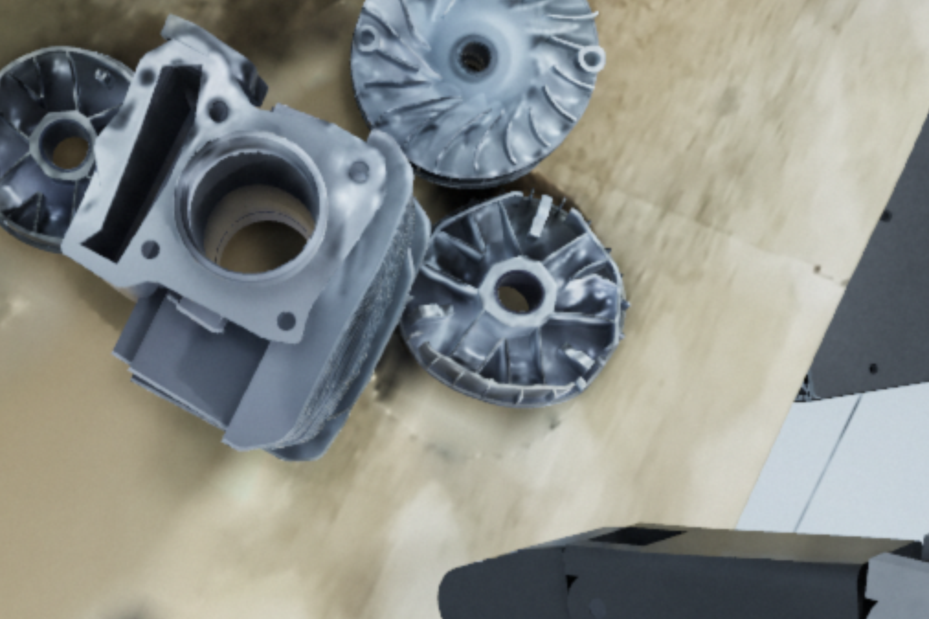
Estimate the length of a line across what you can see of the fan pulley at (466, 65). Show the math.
Real span ≈ 12.7 cm
Edges: (350, 65), (603, 65)
Span in the image = 603 − 350 = 253 px
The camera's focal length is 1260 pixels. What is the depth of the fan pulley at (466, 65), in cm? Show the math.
Depth = focal length × real span / span in the image = 1260 × 12.7 / 253 = 63.2 cm
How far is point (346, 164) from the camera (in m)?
0.50
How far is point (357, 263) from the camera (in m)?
0.51
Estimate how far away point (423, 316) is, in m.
0.64
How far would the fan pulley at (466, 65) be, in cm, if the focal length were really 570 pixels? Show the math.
Depth = focal length × real span / span in the image = 570 × 12.7 / 253 = 28.6 cm
